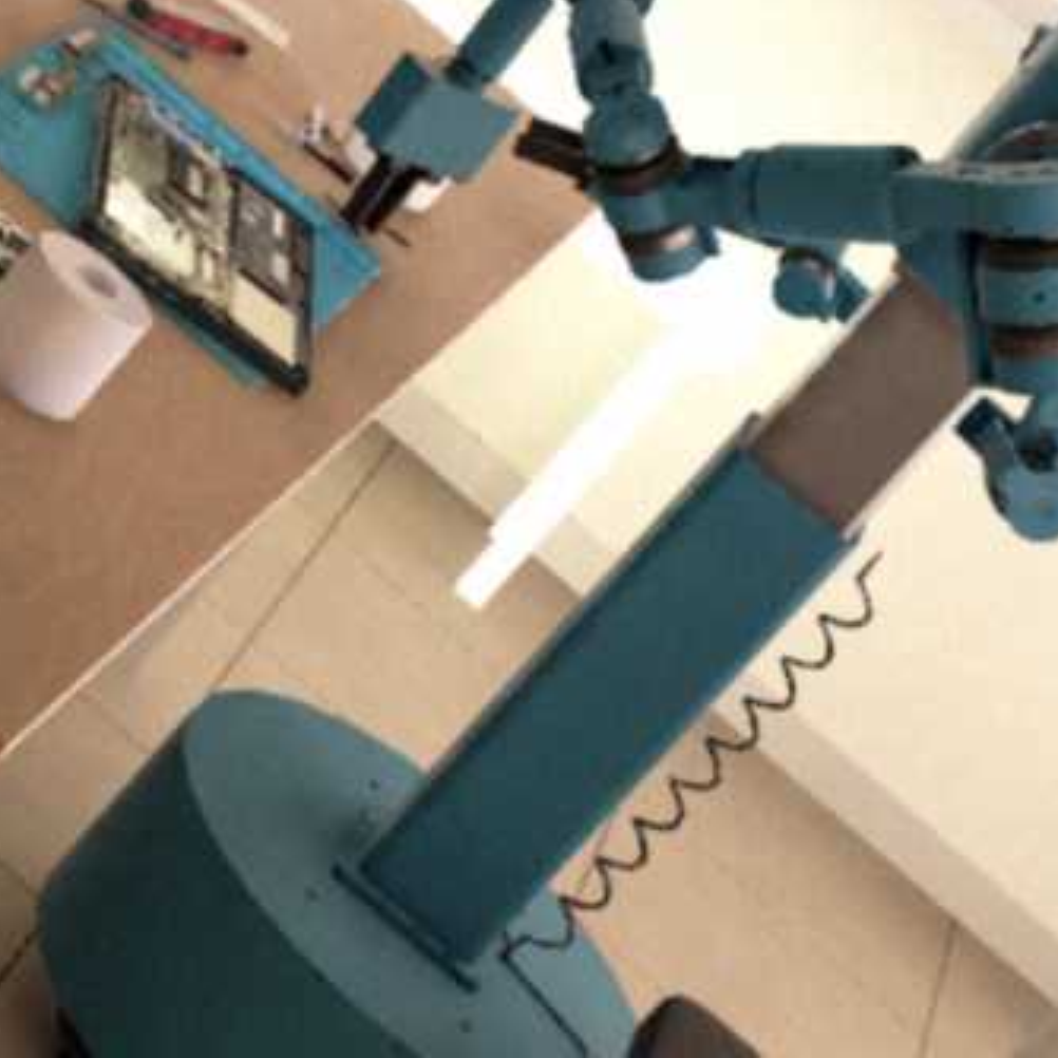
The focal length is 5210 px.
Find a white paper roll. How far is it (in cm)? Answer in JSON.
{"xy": [23, 321], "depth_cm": 387.3}
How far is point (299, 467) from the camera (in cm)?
417.7
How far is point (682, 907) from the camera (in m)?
6.124
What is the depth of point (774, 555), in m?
4.655
